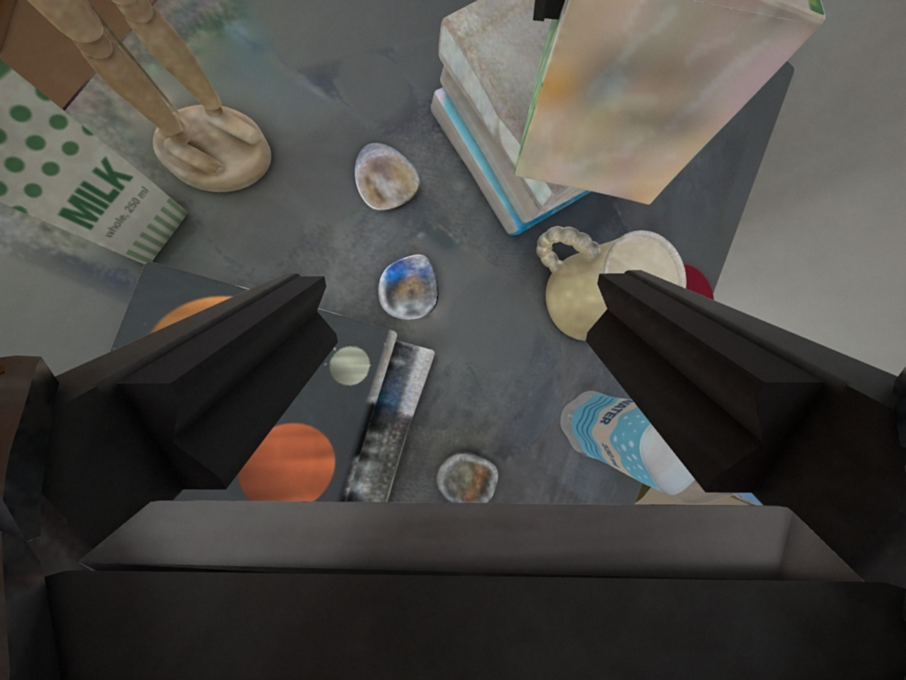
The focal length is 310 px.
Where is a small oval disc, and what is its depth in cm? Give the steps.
Pixel: (462, 482)
Edge pixels: (436, 477), (498, 477)
Span in the image = 498 − 436 = 62 px
Actual span ≈ 6.0 cm
Distance from the camera = focal length × actual span ÷ span in the image = 310 × 6.0 ÷ 62 = 30.0 cm
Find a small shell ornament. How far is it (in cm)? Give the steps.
Pixel: (388, 190)
Edge pixels: (368, 143), (400, 207)
Span in the image = √((400 − 368)² + (207 − 143)²) = 72 px
Actual span ≈ 6.2 cm
Distance from the camera = focal length × actual span ÷ span in the image = 310 × 6.2 ÷ 72 = 26.7 cm
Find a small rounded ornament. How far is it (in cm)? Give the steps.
Pixel: (407, 293)
Edge pixels: (400, 259), (415, 319)
Span in the image = √((415 − 400)² + (319 − 259)²) = 62 px
Actual span ≈ 5.7 cm
Distance from the camera = focal length × actual span ÷ span in the image = 310 × 5.7 ÷ 62 = 28.5 cm
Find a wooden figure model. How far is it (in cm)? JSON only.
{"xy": [208, 130], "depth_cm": 23.8}
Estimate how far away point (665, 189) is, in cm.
36.4
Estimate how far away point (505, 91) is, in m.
0.233
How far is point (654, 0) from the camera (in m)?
0.088
